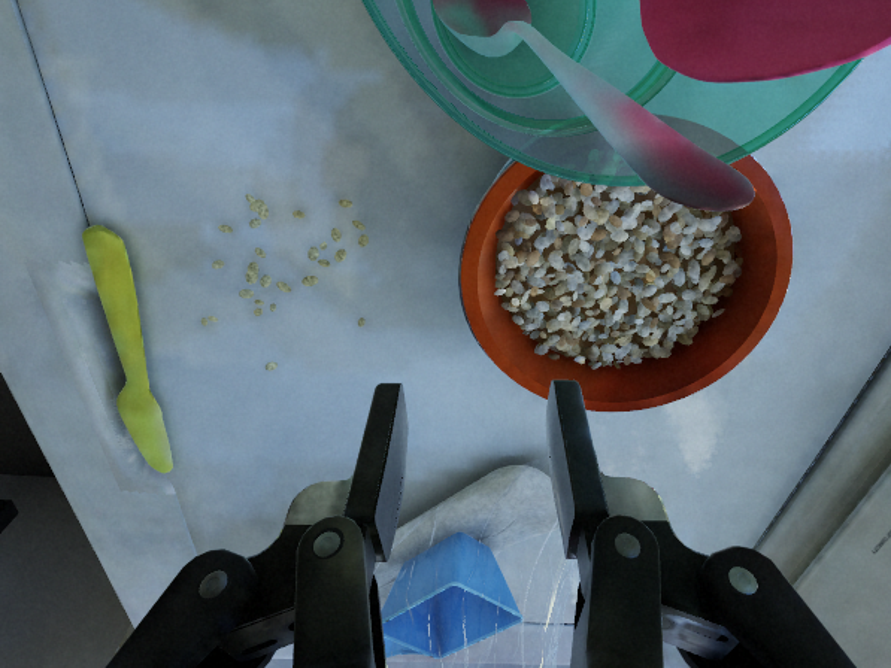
> How far must I push the gripper forward so the fingertips line up with the oats at (605, 249)?
~66 millimeters
> Is the oats at (605, 249) further left than the gripper is?
no
> Please say if pixel (333, 105) is on the left or right of the tool.
left
> How far does the long yellow-green utensil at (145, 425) sit from the gripper fingertips?
~262 millimeters
